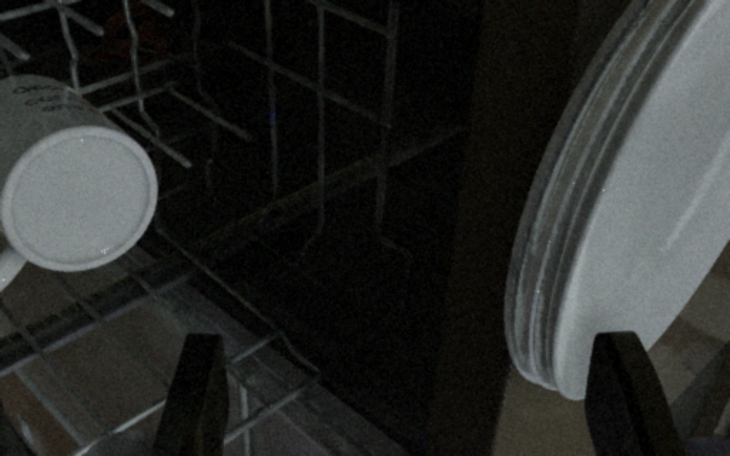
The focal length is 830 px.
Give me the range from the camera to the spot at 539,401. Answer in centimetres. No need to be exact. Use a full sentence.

Measured from the camera, the spot at 539,401 is 42 cm away.

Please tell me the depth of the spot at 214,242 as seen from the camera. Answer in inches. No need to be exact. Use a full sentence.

In this image, the depth of the spot at 214,242 is roughly 24 in.

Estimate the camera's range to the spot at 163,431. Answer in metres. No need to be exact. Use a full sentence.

The camera sees the spot at 163,431 at a depth of 0.14 m.

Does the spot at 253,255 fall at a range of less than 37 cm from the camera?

no

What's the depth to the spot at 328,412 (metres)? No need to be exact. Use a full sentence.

Seen from the camera, the spot at 328,412 lies at a depth of 0.56 m.

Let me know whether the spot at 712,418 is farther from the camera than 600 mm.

yes

